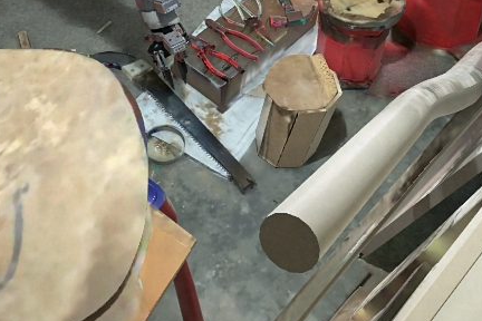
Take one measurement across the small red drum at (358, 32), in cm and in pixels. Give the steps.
Real size ~ 17.6 cm
Opposite edges: (318, 17), (384, 43)
Size in the image = sqrt((384 - 318)**2 + (43 - 17)**2) = 71 px
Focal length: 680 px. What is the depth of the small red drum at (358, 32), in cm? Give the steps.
Depth = focal length * real size / size in the image = 680 * 17.6 / 71 = 168.6 cm
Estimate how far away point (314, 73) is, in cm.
151.5
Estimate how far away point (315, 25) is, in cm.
190.6
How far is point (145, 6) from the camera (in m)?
1.535
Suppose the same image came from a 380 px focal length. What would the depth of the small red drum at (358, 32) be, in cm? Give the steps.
Depth = focal length * real size / size in the image = 380 * 17.6 / 71 = 94.2 cm
